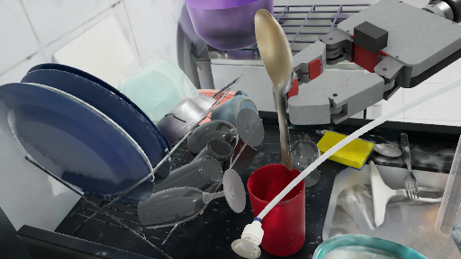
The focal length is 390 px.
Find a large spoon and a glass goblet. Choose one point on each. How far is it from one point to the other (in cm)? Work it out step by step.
Large spoon: at (269, 31), depth ≈ 44.7 cm
Glass goblet: at (161, 202), depth ≈ 58.5 cm
Difference across the image ≈ 26.9 cm
Depth difference = 58.5 − 44.7 = 13.8 cm
Total distance = √(difference across the image² + depth difference²) = √(26.9² + 13.8²) = 30.2 cm
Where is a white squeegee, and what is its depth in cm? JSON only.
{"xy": [385, 193], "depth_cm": 77.7}
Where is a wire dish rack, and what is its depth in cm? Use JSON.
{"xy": [107, 203], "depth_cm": 65.8}
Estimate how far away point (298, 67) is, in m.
0.540
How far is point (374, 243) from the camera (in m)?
0.582
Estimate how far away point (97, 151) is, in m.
0.512
